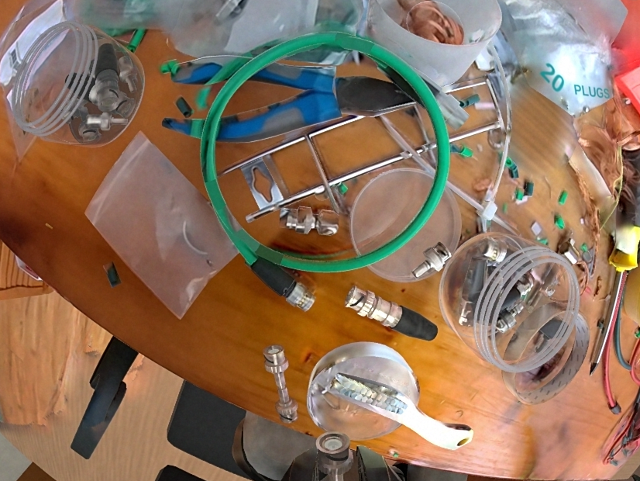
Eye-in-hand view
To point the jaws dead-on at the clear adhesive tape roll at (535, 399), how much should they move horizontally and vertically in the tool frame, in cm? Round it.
The gripper should go 16 cm to the right and 4 cm down.

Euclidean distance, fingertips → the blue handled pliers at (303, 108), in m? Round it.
About 0.16 m.

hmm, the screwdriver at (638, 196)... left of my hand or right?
Right!

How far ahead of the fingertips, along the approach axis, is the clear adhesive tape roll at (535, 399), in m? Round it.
0.08 m ahead.

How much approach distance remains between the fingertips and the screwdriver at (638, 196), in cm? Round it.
5 cm more.

